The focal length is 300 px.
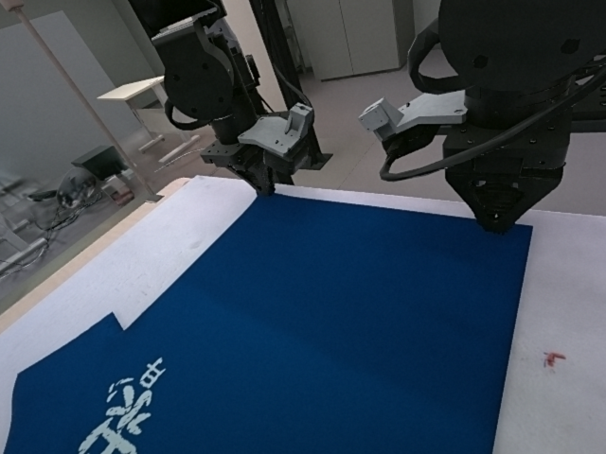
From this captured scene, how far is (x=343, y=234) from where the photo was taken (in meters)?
0.33

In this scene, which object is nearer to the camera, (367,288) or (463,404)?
(463,404)

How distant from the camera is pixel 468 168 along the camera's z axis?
208mm

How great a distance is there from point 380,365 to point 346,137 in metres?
1.98

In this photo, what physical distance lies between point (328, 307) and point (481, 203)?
152 mm

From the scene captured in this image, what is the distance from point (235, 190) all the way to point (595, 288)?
44.1cm

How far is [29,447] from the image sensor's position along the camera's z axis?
0.836 feet

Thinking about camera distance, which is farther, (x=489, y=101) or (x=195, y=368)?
(x=195, y=368)

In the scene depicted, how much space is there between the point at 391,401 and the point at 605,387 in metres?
0.12

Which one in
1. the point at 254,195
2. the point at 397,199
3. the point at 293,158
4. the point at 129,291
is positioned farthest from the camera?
the point at 254,195

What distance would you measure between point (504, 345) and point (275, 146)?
0.880 feet

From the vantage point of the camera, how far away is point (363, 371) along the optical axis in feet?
0.71

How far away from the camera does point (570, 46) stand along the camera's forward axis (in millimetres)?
101

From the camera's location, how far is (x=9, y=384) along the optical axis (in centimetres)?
32.8

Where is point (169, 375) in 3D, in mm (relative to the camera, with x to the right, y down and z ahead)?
(-118, 131, 265)

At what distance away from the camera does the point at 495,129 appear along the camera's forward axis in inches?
7.63

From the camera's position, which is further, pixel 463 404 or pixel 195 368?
pixel 195 368

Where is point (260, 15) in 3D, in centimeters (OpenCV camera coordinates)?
(-19.7, -98.5, 139.1)

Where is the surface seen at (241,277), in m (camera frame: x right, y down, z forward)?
(-0.067, 0.056, 0.328)

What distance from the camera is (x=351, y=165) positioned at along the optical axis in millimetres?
1742

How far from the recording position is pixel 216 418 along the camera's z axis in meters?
0.22

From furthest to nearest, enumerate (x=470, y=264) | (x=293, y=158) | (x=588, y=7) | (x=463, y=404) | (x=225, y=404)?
(x=293, y=158)
(x=470, y=264)
(x=225, y=404)
(x=463, y=404)
(x=588, y=7)

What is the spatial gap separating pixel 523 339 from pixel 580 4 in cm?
19.4
